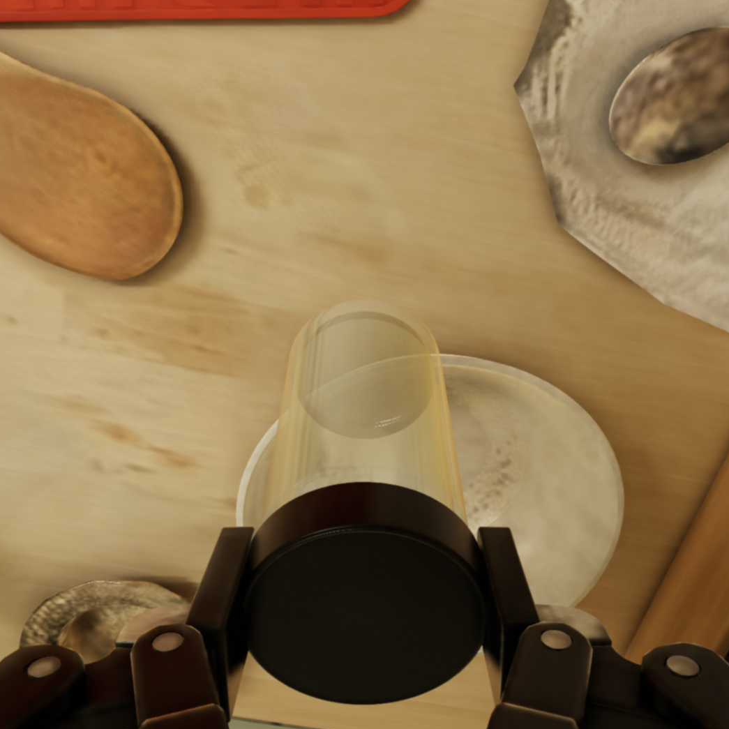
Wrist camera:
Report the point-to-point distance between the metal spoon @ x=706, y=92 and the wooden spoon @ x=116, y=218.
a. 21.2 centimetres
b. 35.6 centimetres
a

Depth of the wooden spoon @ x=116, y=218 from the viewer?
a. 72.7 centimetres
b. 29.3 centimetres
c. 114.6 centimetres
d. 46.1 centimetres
b

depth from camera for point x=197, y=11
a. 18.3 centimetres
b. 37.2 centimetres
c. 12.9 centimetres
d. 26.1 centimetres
d

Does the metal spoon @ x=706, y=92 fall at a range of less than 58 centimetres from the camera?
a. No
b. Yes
b

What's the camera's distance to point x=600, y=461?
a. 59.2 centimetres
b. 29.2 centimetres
b

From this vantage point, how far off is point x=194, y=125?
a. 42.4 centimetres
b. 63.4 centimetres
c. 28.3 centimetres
c

